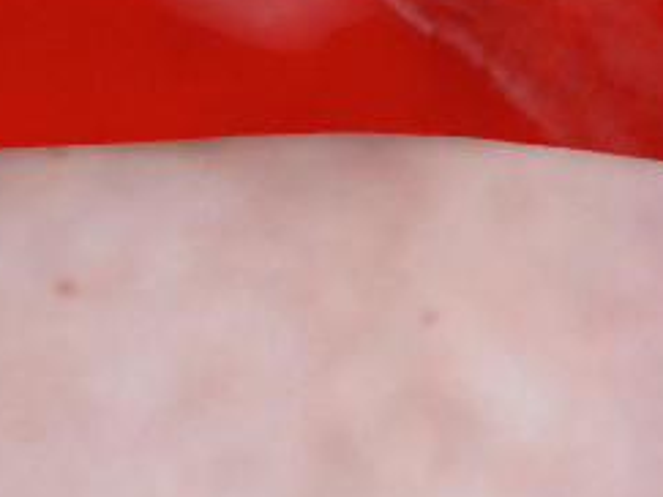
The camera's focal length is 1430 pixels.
Q: Need depth of pixel (470, 55) from the camera. Tell me briefly.
A: About 21.0cm.
Q: Pixel (25, 299) to pixel (285, 331), how far? Tell me briefly.
A: I'd say 1.4cm.
Q: Compute the depth of pixel (285, 331) in camera coordinates. Tell me briefly.
A: Roughly 7.5cm.
Q: Estimate, in the real 3D scene, the distance from pixel (470, 55) to pixel (574, 233). Tell me briefly.
A: 13.9cm
